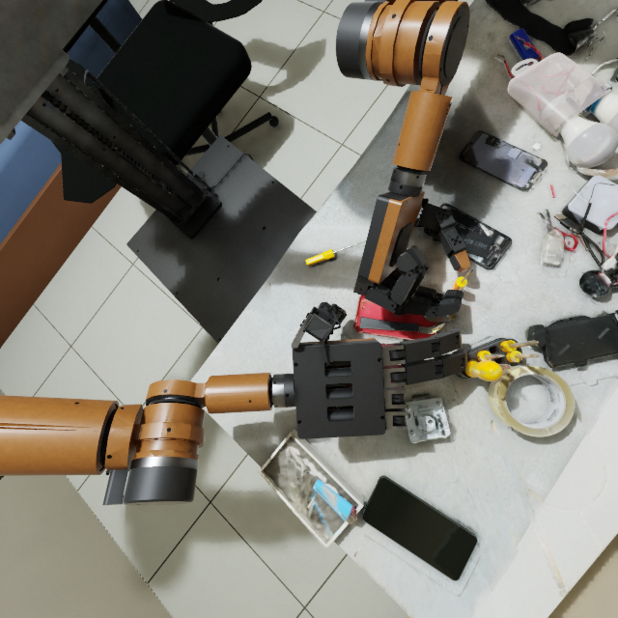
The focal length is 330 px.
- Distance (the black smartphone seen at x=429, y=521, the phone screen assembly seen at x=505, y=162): 62.2 cm
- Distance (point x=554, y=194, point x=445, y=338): 34.1 cm
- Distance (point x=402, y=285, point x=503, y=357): 20.6 cm
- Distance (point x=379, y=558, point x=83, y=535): 150.3 cm
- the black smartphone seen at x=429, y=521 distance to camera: 52.2 cm
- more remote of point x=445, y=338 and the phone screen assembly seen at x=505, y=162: the phone screen assembly seen at x=505, y=162
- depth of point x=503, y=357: 50.6 cm
